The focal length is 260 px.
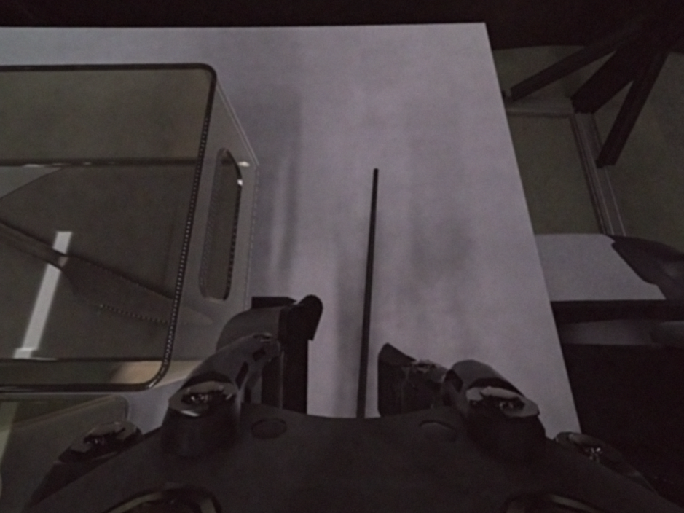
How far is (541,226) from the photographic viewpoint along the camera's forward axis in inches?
35.41

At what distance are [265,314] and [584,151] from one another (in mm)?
1331

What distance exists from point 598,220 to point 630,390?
0.761 meters

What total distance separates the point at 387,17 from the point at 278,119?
114.9 cm

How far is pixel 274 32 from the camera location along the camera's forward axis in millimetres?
243

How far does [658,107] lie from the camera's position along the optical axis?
3.467 feet

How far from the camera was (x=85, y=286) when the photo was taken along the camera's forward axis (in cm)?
16.7

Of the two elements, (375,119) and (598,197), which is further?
(598,197)

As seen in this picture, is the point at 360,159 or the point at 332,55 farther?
the point at 332,55

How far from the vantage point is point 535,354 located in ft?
0.542

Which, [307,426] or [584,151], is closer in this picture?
[307,426]

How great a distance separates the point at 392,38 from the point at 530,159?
0.990m

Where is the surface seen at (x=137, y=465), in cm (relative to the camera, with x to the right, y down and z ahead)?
(-2.5, 2.5, 3.1)

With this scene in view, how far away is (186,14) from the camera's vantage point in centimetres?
99.9

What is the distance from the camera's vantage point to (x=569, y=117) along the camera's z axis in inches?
40.11

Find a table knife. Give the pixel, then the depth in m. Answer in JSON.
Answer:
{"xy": [153, 307], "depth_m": 0.162}

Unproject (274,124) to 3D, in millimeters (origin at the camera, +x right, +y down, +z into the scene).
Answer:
(-57, -110, 214)

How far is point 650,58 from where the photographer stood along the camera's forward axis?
2.664 ft
